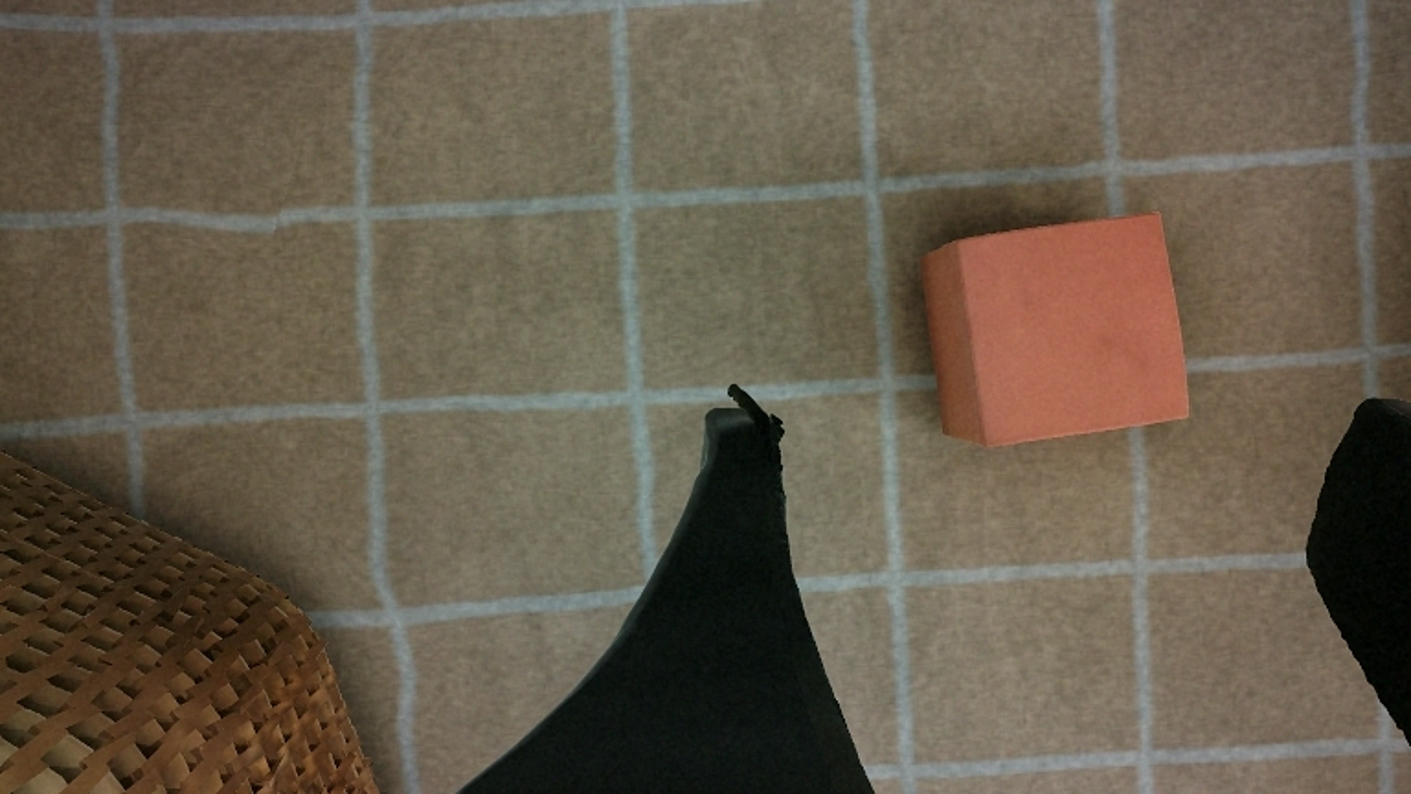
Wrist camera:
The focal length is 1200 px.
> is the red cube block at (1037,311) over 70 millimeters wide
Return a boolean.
false
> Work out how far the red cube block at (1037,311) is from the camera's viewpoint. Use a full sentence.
The red cube block at (1037,311) lies at roughly 200 millimeters from the camera.
